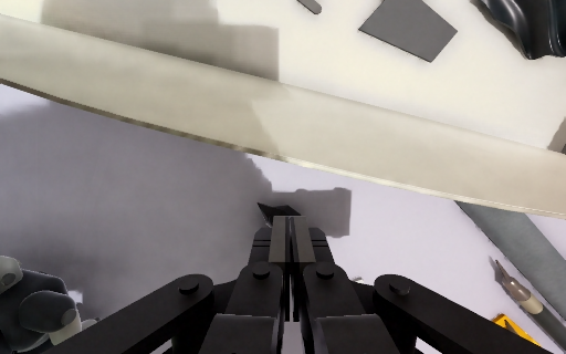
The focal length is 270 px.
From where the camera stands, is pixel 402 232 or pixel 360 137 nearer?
pixel 360 137

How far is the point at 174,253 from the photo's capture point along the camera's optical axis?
5.72 inches

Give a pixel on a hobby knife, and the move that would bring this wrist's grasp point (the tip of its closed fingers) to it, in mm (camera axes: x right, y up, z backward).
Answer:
(519, 290), offset (121, -31, -29)

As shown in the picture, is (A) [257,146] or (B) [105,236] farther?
(B) [105,236]

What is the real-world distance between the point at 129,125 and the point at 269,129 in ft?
0.308

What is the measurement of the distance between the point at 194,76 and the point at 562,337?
0.746 ft

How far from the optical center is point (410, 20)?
0.111 metres

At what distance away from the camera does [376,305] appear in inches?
2.71

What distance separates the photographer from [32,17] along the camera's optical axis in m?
0.113

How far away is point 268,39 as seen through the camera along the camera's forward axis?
4.55 inches

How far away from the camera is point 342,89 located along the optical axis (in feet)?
0.398

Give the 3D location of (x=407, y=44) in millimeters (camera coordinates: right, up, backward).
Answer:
(52, 55, -114)

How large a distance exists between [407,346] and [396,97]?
0.318 ft

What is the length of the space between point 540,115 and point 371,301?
124 millimetres

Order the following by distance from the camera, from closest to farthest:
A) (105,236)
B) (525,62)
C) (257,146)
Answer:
(257,146)
(525,62)
(105,236)

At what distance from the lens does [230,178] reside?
134 millimetres

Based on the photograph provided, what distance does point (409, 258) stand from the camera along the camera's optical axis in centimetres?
14.7

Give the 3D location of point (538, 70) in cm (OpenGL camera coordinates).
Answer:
(11.2, 4.7, -12.0)
